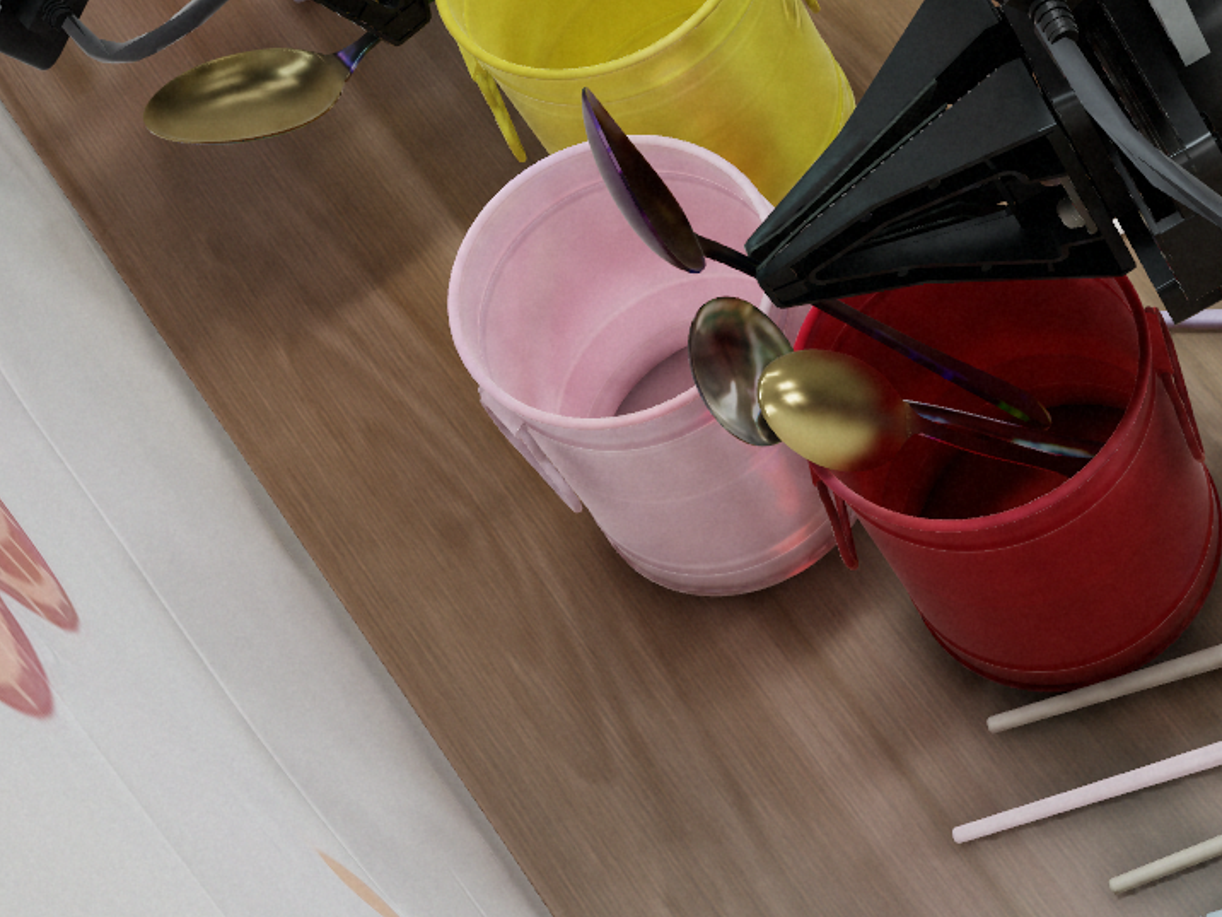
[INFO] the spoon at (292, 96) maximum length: 6.1 centimetres
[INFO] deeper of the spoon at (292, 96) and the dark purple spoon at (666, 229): The spoon
